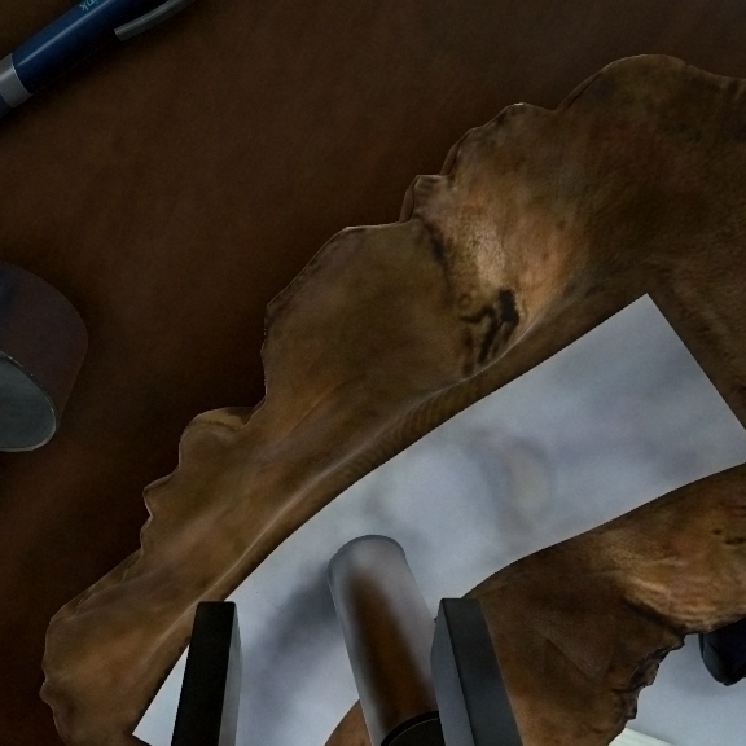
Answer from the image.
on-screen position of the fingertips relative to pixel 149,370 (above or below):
below
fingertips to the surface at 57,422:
9.5 cm
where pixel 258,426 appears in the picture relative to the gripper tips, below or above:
above
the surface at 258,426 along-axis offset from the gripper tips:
6.2 cm
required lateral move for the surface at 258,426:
left
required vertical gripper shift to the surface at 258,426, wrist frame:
0.3 cm up
